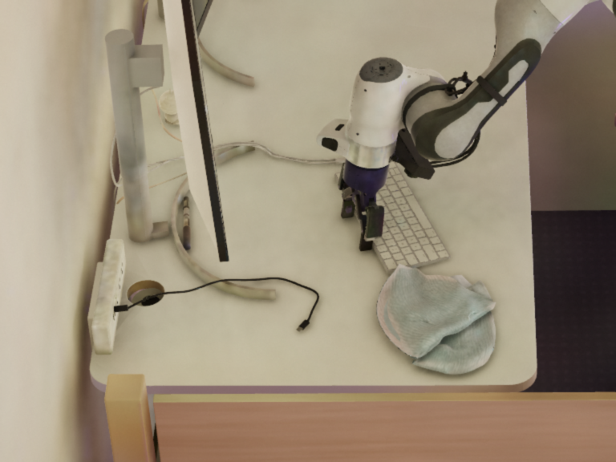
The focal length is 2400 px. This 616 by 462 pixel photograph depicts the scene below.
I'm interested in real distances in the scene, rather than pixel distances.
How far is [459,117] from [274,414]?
1.883 ft

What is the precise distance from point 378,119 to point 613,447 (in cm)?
66.0

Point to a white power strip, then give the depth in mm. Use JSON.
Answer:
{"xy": [107, 282], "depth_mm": 3986}

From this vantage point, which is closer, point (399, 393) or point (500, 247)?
point (399, 393)

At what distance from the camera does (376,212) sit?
4.052 meters

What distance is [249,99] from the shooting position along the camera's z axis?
446.2cm

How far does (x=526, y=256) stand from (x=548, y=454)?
40.8cm

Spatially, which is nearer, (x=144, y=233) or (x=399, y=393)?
(x=399, y=393)

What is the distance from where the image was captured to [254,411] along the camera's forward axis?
149.72 inches

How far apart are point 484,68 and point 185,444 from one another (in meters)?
1.052

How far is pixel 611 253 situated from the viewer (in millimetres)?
5478

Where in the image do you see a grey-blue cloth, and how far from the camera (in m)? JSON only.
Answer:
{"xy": [460, 326], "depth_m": 3.942}

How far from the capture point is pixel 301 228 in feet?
13.713

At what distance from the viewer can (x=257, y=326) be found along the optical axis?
13.121 feet

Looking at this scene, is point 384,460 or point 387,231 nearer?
point 384,460

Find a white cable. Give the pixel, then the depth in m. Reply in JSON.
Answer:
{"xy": [342, 160], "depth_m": 4.306}

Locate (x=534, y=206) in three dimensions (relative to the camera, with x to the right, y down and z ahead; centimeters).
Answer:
(52.6, -5.7, 558.5)

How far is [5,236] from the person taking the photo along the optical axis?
3.340 m

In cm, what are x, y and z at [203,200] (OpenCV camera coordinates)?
(-16.6, -4.9, 382.0)

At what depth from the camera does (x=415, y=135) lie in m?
3.944

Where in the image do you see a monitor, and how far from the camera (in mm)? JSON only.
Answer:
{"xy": [187, 65], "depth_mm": 3661}

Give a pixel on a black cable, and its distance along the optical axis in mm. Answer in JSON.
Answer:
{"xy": [302, 326], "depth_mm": 3983}
